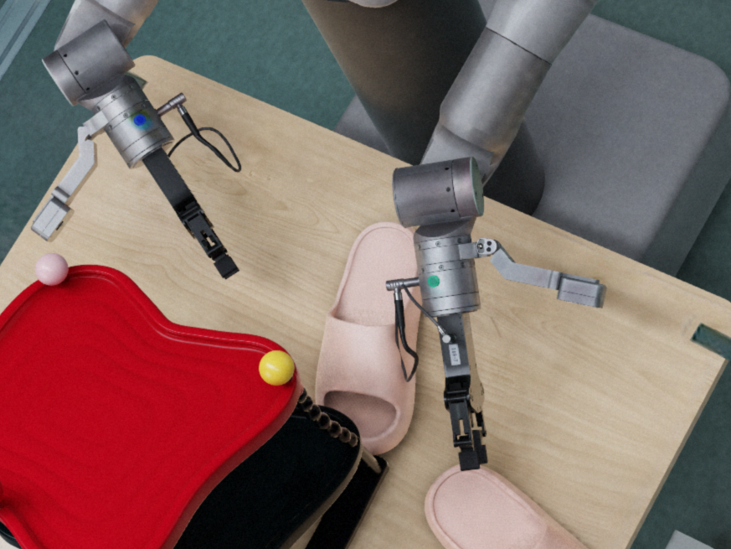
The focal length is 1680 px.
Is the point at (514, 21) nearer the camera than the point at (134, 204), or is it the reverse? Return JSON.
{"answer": "point at (514, 21)"}
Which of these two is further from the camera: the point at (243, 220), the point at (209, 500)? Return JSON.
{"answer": "point at (243, 220)"}
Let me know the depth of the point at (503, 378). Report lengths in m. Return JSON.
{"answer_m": 1.75}
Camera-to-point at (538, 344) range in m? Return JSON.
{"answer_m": 1.75}
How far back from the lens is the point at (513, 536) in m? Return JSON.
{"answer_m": 1.66}
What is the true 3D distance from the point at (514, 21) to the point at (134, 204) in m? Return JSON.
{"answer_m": 0.57}
